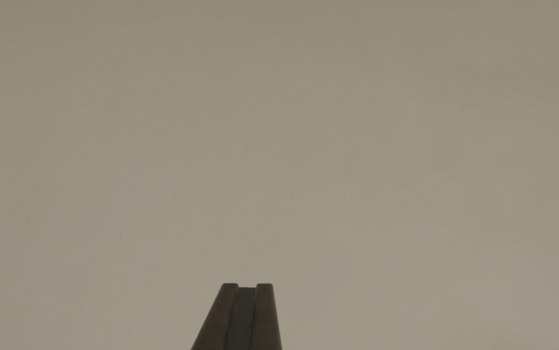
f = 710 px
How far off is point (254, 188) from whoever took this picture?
98 centimeters
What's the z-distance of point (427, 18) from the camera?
111 centimeters
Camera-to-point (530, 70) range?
100 centimeters
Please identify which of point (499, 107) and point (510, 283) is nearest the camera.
point (510, 283)
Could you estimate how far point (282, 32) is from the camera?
117 centimeters
